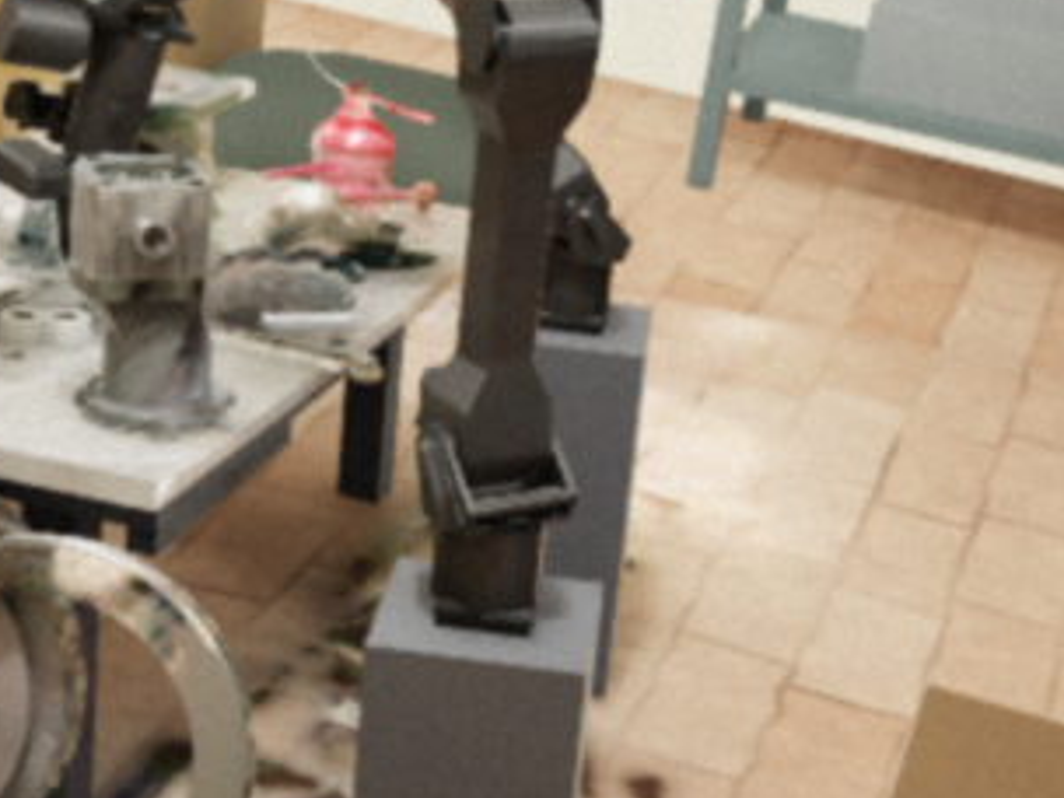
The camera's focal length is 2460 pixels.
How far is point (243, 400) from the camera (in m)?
1.92
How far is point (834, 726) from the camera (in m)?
2.25
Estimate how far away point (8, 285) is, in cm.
214.1
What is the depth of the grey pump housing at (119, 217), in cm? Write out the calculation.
Actual size ≈ 10.4 cm
Edge pixels: (70, 217), (212, 217)
Apparent size = 212 - 70 = 142 px
Distance from the camera = focal length × actual size / apparent size = 2460 × 10.4 / 142 = 180.2 cm
